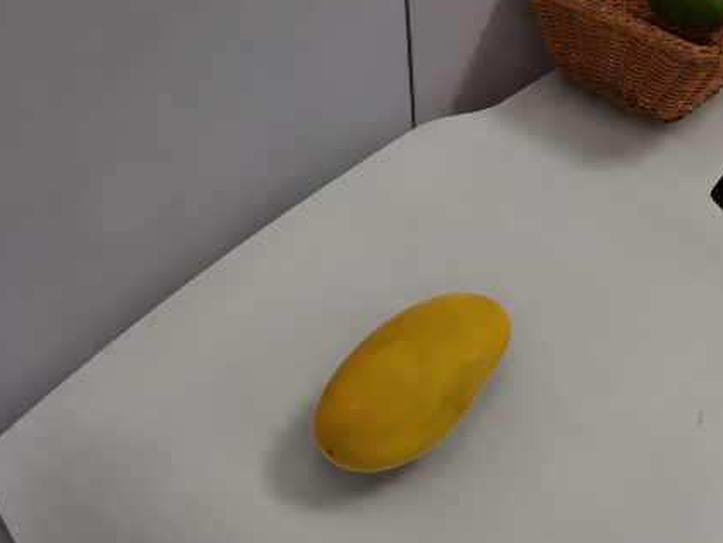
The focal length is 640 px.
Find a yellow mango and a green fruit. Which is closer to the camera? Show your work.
Yellow mango: at (379, 420), depth ≈ 27.3 cm
Green fruit: at (691, 12), depth ≈ 47.4 cm
Compare the depths: 27.3 < 47.4
Closer to the camera: yellow mango
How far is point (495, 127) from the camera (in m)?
0.46
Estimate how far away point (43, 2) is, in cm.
22.1
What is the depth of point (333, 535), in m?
0.30
